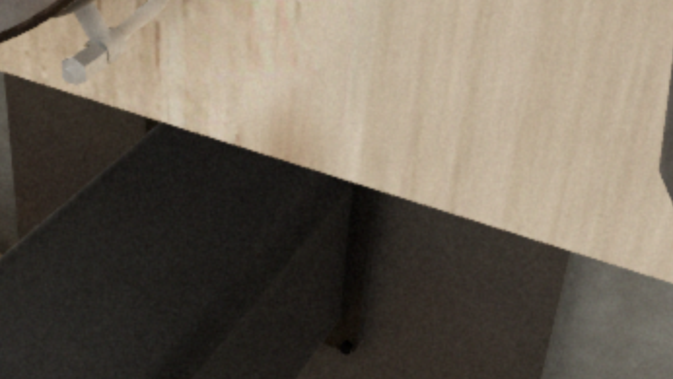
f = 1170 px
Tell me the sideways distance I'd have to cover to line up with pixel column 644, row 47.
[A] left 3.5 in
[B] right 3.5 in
B
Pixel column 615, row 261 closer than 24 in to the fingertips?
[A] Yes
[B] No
A
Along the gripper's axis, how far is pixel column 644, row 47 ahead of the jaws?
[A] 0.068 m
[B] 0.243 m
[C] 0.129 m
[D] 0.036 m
B
